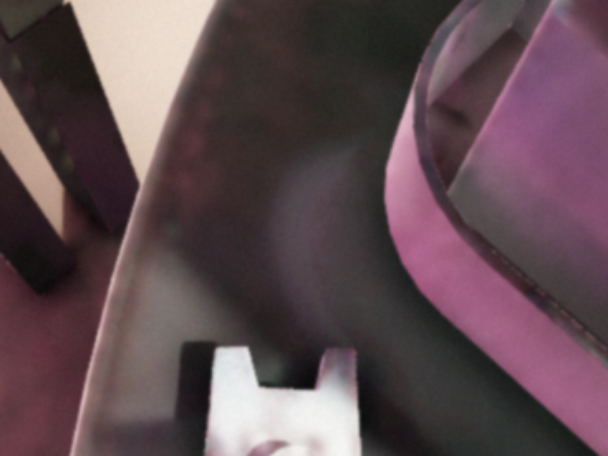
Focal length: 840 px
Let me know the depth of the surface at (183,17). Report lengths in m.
0.98 m
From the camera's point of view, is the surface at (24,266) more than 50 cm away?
Yes
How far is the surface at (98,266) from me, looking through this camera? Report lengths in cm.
87 cm
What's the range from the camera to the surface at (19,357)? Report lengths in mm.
830 mm
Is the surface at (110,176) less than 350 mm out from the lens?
No
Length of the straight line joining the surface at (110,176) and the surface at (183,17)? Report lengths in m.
0.28 m
